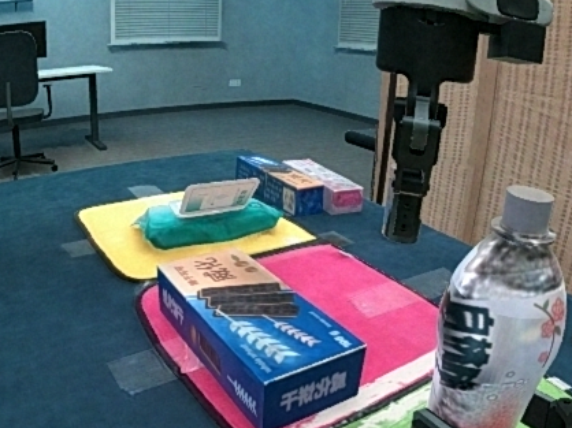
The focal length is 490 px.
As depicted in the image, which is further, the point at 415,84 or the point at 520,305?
the point at 415,84

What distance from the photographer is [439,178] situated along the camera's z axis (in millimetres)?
1436

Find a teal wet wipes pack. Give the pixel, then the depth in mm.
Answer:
[219,200], 649 mm

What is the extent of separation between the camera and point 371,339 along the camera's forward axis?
0.468 metres

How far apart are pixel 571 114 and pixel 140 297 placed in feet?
3.203

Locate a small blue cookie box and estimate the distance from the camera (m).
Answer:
(297, 201), 0.766 m

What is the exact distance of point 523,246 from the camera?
20.8cm

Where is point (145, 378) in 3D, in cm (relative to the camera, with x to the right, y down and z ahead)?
(-12.0, 14.1, 39.7)

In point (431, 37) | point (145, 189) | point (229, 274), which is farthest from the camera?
point (145, 189)

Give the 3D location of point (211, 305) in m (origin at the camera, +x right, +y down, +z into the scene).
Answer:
(-0.063, 0.078, 0.410)

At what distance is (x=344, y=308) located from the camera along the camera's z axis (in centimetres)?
52.2

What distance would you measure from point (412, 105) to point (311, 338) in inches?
7.43

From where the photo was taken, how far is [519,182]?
1.151 metres

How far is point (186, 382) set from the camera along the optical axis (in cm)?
39.2

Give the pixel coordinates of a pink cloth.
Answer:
[386,324]

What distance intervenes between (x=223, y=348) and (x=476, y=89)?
45.03 inches

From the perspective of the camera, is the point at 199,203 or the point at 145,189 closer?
the point at 199,203

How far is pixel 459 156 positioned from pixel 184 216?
3.147 ft

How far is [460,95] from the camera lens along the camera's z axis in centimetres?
131.3

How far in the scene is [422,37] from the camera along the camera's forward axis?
1.023ft
